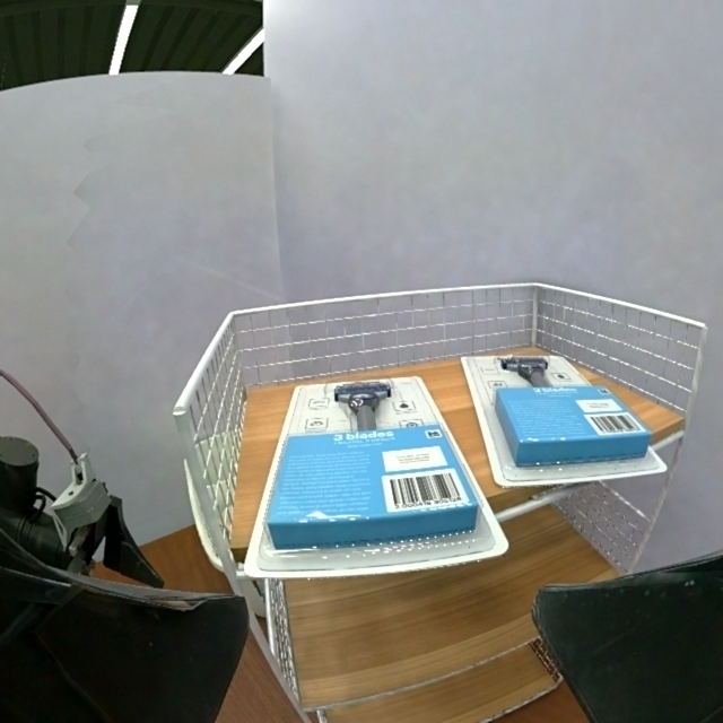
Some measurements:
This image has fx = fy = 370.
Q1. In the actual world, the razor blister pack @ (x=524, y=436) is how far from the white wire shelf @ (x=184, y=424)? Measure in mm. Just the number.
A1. 150

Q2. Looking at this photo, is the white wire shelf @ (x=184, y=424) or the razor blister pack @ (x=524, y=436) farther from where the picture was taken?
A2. razor blister pack

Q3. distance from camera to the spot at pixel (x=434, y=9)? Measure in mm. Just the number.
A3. 322

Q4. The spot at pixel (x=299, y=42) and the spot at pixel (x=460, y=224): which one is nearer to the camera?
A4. spot at pixel (x=460, y=224)

